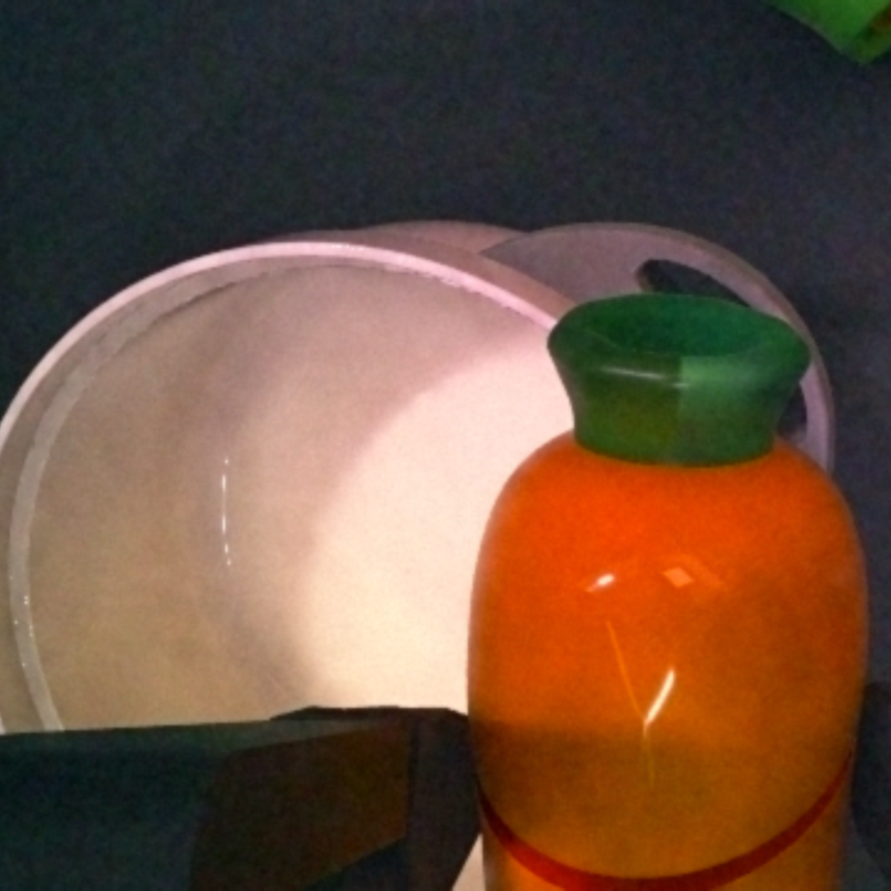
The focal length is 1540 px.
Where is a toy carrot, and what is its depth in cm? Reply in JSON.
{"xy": [738, 681], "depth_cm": 12.3}
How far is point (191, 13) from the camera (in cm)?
24.9
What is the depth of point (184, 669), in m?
0.262
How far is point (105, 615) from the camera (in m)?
0.245
